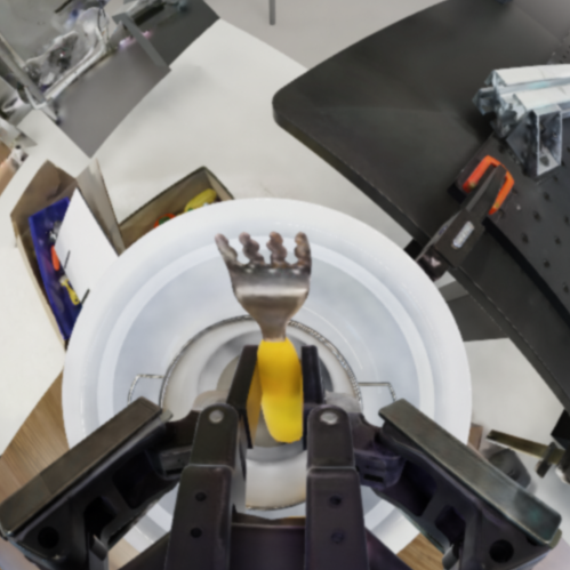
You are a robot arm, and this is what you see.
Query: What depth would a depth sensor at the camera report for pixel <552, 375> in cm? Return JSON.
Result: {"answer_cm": 18.0}
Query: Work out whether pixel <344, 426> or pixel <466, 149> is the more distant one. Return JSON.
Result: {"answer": "pixel <466, 149>"}
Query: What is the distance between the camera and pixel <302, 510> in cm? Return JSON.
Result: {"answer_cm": 17.4}
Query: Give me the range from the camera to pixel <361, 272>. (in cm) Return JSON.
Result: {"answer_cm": 16.8}
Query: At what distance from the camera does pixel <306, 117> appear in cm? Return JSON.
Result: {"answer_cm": 21.7}
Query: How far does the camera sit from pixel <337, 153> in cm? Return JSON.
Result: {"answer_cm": 21.0}
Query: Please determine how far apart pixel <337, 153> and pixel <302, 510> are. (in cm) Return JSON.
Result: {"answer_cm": 23.2}
